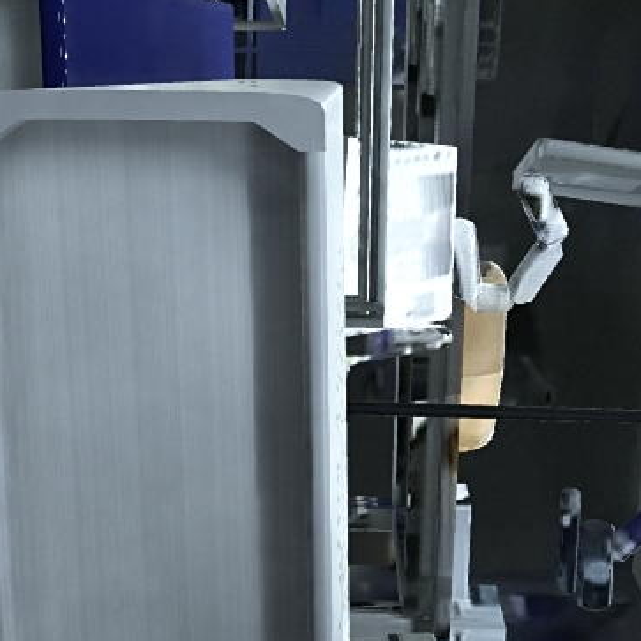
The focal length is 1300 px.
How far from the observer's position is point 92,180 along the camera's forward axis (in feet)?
0.414

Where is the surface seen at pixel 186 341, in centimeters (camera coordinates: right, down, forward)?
(-1.3, 0.2, 12.9)

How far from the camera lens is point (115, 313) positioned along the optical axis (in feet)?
0.422

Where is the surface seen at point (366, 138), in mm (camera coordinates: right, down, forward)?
(70, -279, 2016)

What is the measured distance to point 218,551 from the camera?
133 millimetres

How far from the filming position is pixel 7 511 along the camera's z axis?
5.15 inches

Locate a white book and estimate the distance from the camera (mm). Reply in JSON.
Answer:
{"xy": [228, 569], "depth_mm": 133}

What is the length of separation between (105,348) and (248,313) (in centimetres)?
1.5

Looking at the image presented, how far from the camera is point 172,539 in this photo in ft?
0.436

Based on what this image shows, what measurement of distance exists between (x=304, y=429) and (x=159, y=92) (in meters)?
0.035

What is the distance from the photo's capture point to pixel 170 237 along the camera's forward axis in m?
0.127

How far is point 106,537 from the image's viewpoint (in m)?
0.133

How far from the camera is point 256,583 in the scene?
133mm
